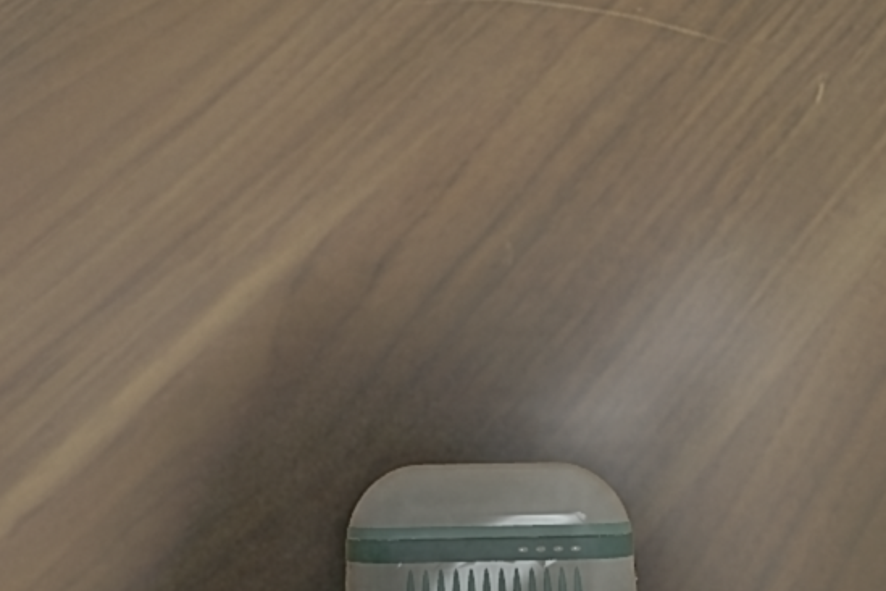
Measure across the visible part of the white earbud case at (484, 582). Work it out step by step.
Real size ≈ 5.9 cm
Edge pixels: (345, 585), (637, 580)
Apparent size = √((637 - 345)² + (585 - 580)²) = 292 px
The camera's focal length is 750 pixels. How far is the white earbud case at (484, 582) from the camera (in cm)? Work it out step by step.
Distance from the camera = focal length · real size / apparent size = 750 · 5.9 / 292 = 15.2 cm
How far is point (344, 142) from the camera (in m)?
0.201
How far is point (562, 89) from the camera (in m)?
0.206
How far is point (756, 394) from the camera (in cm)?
18.1
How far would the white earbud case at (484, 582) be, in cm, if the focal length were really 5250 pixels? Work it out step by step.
Distance from the camera = focal length · real size / apparent size = 5250 · 5.9 / 292 = 106.1 cm
